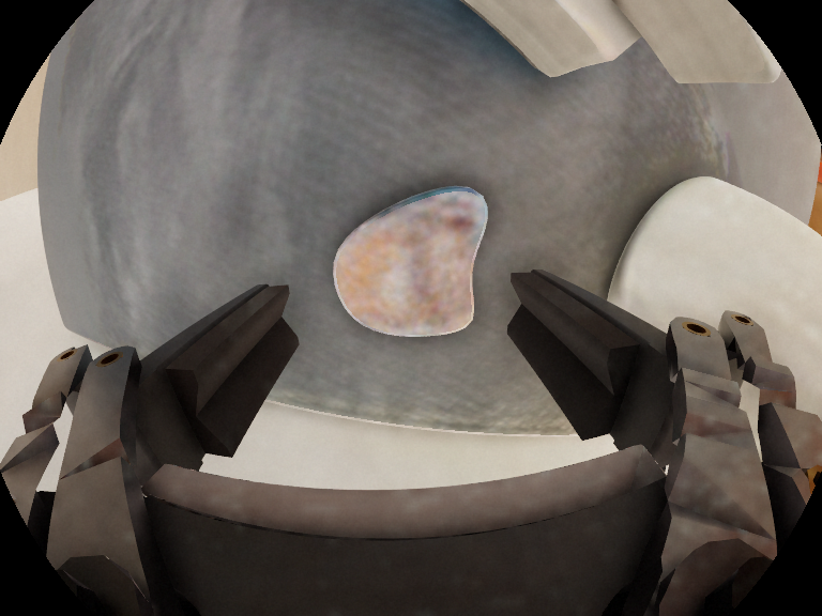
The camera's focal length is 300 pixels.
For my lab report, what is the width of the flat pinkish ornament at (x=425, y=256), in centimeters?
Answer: 5.0 cm.
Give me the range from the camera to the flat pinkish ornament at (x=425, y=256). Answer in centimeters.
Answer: 10.8 cm.
